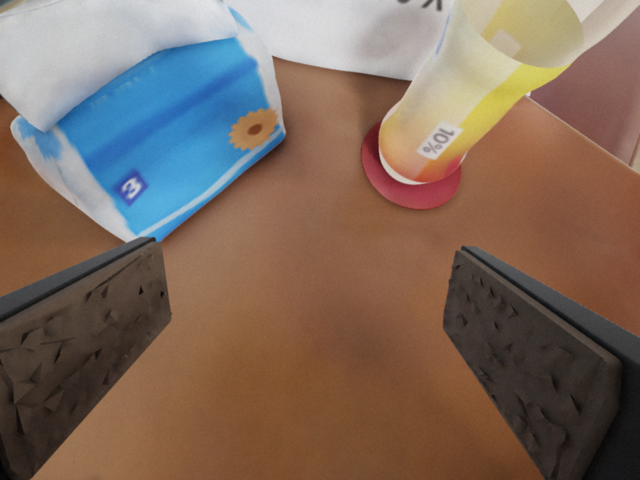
- the clear plastic bottle at (432, 131) range from camera: 18.6 cm
- spatial distance the clear plastic bottle at (432, 131) to the spot at pixel (176, 156): 15.9 cm
- distance between the spot at pixel (99, 370) and the spot at pixel (148, 101): 14.1 cm
- the spot at pixel (137, 135) distance from the spot at pixel (50, 145): 3.5 cm
- depth at the spot at pixel (137, 135): 15.2 cm
- distance the spot at pixel (475, 87) to the spot at pixel (164, 157): 17.5 cm
- distance camera to the spot at pixel (99, 370): 5.8 cm
